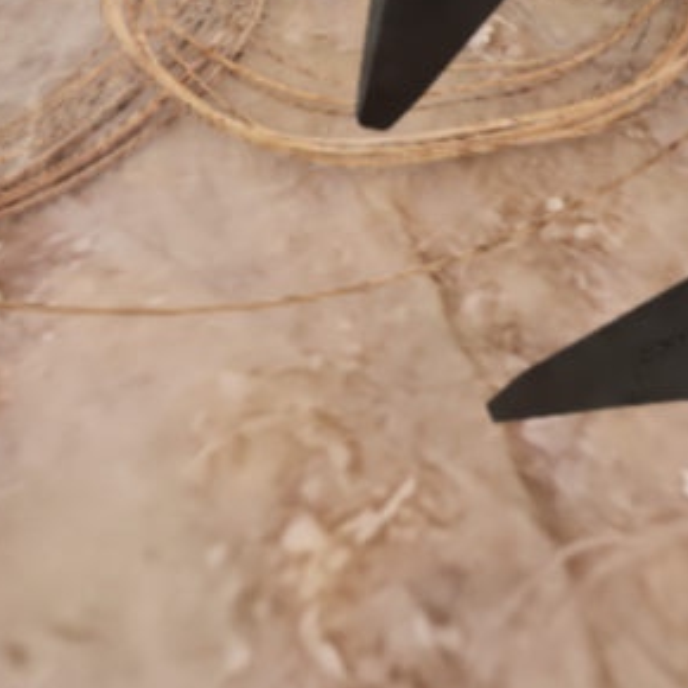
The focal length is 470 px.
Operator: closest to cam between the point at <41, 55> and the point at <257, 449>? Answer in a sentence.
Robot: Of the point at <41, 55> and the point at <257, 449>, the shallower in depth is the point at <257, 449>.
Operator: What's the distance between the point at <660, 39> and the point at <321, 176>, in inches? Answer in a sentence.
Robot: Taking depth into account, the point at <660, 39> and the point at <321, 176> are 13.3 inches apart.
Operator: Which is the closer of the two, the point at <321, 176> or the point at <304, 610>? Answer in a sentence.
Robot: Between the point at <321, 176> and the point at <304, 610>, the lens is nearest to the point at <304, 610>.
